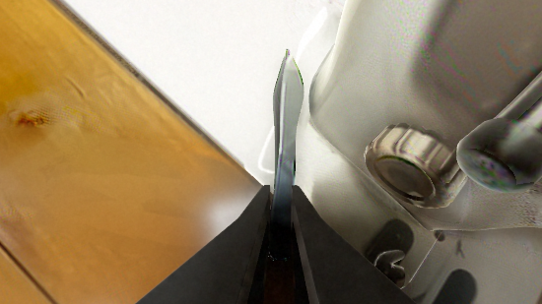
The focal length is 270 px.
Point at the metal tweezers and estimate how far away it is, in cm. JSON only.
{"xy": [286, 174], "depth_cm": 12.2}
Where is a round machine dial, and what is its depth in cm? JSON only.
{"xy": [408, 170], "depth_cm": 8.5}
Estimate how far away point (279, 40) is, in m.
0.150
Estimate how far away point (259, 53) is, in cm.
14.6
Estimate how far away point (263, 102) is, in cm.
13.8
